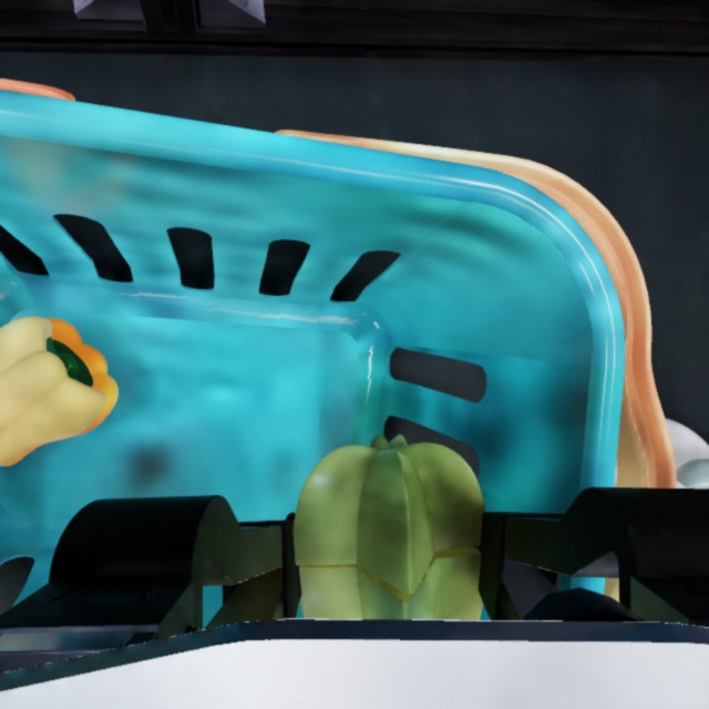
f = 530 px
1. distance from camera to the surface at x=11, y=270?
~212 mm.
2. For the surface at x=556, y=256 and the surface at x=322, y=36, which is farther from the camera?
The surface at x=322, y=36.
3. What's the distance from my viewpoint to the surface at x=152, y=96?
~234 mm.
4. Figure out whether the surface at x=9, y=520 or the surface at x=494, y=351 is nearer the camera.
The surface at x=494, y=351.
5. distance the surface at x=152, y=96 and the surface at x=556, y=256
~192 mm.
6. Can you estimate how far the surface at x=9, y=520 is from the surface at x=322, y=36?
~251 mm.
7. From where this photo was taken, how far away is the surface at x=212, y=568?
~80 mm.
